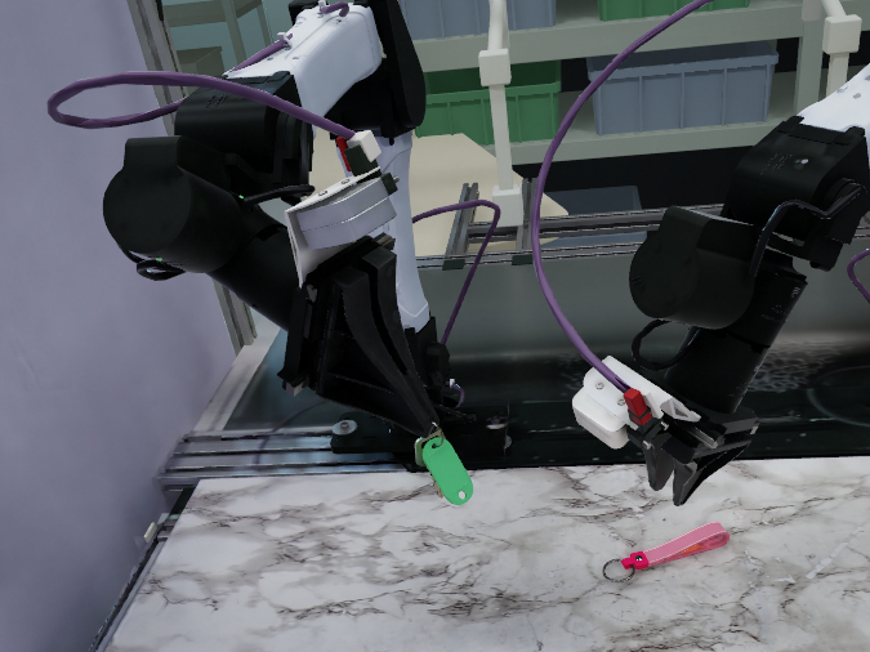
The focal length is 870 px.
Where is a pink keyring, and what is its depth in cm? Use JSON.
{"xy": [708, 541], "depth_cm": 82.5}
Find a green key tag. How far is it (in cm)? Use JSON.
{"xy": [454, 477], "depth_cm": 58.7}
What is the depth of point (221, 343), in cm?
121.8
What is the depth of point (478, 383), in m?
1.107
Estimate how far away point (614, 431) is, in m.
0.563
